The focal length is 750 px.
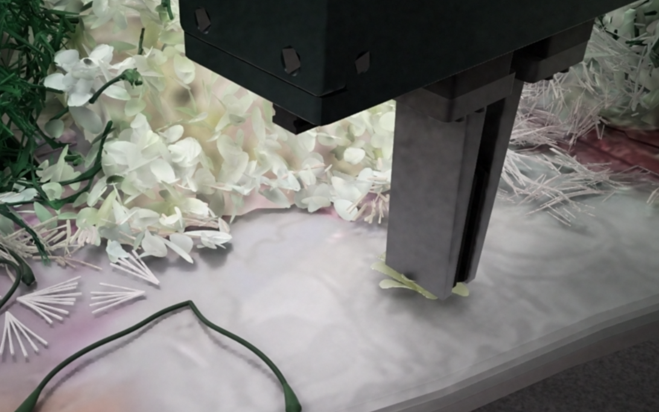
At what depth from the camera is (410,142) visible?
210 millimetres

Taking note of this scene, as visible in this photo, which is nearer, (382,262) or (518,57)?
(518,57)

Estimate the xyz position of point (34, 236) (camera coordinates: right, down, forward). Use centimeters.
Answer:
(-10.8, 1.1, 27.1)

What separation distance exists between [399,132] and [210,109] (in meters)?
0.124

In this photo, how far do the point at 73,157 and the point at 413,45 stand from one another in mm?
160

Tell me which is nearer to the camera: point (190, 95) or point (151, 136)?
point (151, 136)

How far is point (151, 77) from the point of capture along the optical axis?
30.7cm

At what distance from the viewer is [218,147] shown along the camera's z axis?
293mm

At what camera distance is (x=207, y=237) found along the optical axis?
26.8 centimetres

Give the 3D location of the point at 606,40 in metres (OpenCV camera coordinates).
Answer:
(0.134, -0.080, 0.364)

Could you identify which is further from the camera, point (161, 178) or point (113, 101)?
point (113, 101)

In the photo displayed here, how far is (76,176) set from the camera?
303 mm

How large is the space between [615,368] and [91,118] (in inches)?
51.55

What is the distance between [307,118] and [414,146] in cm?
7.7

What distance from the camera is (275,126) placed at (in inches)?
12.11

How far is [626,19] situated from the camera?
1.392ft

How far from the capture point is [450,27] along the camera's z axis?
5.93 inches
